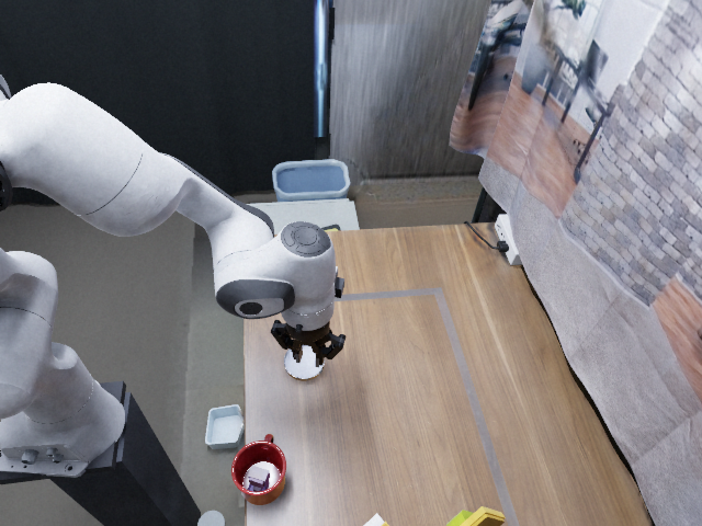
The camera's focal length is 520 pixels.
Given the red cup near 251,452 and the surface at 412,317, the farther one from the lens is the surface at 412,317.
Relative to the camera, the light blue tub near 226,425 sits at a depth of 1.91m.
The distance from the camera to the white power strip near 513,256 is 1.30m.
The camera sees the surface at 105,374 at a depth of 2.02m.
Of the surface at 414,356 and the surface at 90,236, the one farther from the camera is the surface at 90,236.
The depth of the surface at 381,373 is 1.12m.
